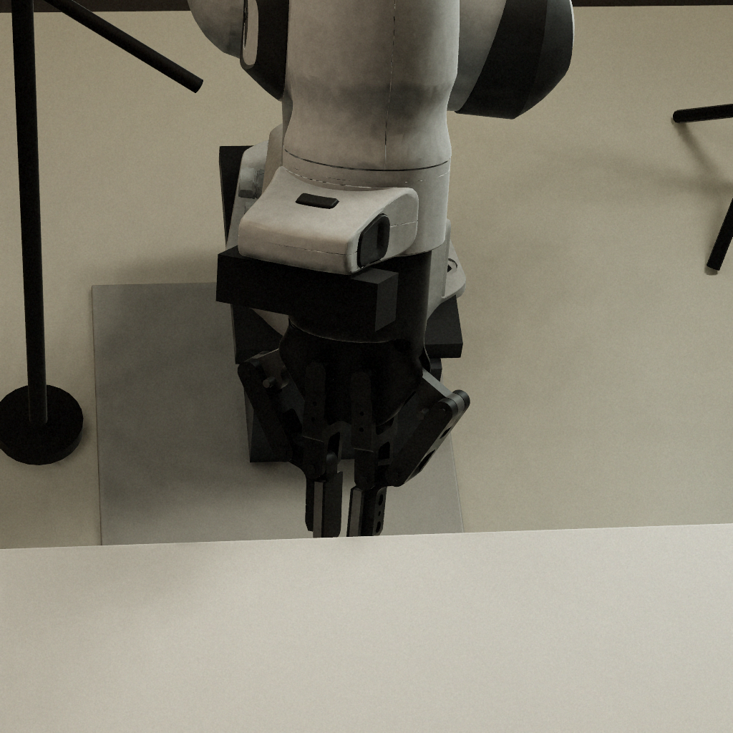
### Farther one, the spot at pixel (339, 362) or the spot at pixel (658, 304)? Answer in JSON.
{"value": "spot at pixel (658, 304)"}

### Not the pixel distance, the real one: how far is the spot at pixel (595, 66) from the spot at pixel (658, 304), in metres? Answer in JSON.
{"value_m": 0.27}

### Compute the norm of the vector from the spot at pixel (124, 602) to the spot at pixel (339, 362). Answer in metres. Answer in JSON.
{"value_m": 0.17}

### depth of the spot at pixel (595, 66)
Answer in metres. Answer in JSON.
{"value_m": 2.31}

